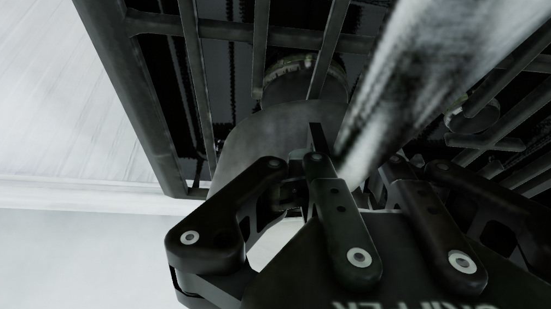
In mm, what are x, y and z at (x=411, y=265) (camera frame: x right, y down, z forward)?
(37, 30, 78)

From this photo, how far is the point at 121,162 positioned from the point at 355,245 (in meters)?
0.602

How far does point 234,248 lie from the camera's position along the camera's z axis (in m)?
0.080

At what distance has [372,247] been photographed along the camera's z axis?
7.6 cm

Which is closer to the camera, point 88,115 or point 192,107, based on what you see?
point 192,107

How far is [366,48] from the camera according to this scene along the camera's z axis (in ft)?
0.722

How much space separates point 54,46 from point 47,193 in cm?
42.7

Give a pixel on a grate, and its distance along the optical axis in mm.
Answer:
(132,70), 237 mm

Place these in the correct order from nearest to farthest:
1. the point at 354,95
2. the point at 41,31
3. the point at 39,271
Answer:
the point at 354,95 < the point at 39,271 < the point at 41,31

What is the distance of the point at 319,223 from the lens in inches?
3.64

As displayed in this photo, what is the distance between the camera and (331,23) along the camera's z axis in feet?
0.653

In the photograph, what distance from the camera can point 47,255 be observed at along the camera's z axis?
48.5cm

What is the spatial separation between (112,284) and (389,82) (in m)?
0.550

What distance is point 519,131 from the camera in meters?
0.409

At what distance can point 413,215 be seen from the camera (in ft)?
0.289

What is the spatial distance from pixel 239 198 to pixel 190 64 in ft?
0.550

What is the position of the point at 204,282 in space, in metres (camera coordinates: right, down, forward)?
(-0.020, 0.036, 0.081)

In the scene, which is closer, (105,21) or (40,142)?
(105,21)
